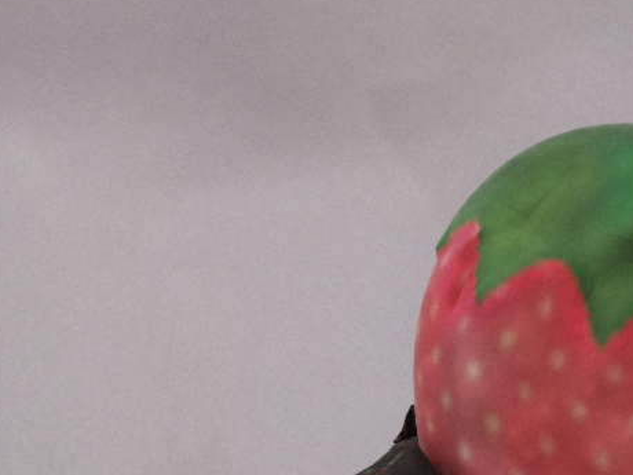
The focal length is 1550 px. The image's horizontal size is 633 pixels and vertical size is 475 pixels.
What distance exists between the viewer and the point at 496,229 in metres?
0.17

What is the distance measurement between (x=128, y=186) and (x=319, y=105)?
0.04 metres

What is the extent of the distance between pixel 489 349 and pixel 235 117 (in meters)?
0.14

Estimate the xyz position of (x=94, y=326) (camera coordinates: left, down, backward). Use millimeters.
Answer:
(44, 18, -304)

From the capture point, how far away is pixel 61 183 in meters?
0.30

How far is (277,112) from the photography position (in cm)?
29.8

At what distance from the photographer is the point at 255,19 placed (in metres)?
0.30

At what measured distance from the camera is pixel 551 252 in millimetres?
161

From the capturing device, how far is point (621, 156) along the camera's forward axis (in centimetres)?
16.6

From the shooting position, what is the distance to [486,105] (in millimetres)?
297

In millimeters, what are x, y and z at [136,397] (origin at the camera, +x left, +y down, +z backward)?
(35, 31, -305)

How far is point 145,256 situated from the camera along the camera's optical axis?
0.990 feet

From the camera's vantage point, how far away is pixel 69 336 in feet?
1.00

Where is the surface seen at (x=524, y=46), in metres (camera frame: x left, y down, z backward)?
(-0.039, -0.036, -0.296)
